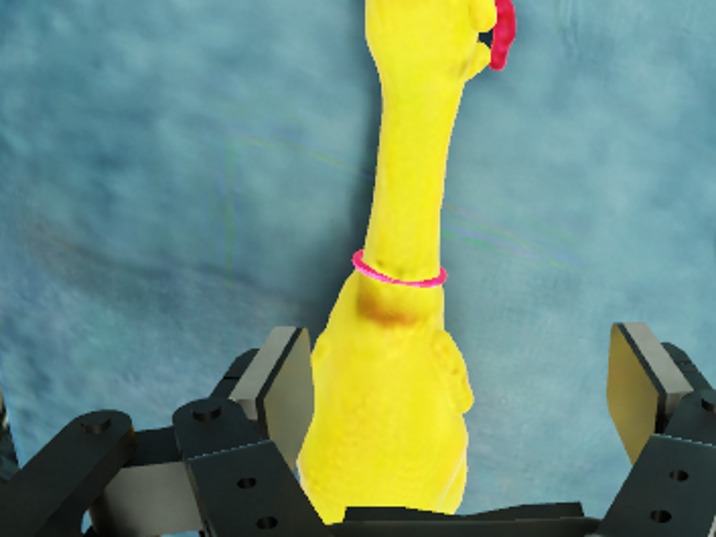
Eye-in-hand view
From the spot at pixel (x=37, y=515) to the yellow rubber chicken seen at (x=398, y=458) it is 18.9 cm.
Comparing the spot at pixel (x=130, y=477) and the yellow rubber chicken seen at (x=398, y=458), the more distant object is the yellow rubber chicken seen at (x=398, y=458).
The distance from the spot at pixel (x=130, y=477) to the spot at pixel (x=694, y=497) is 8.4 cm.
Between the spot at pixel (x=694, y=497) and the spot at pixel (x=380, y=430), the one closer to the camera is the spot at pixel (x=694, y=497).
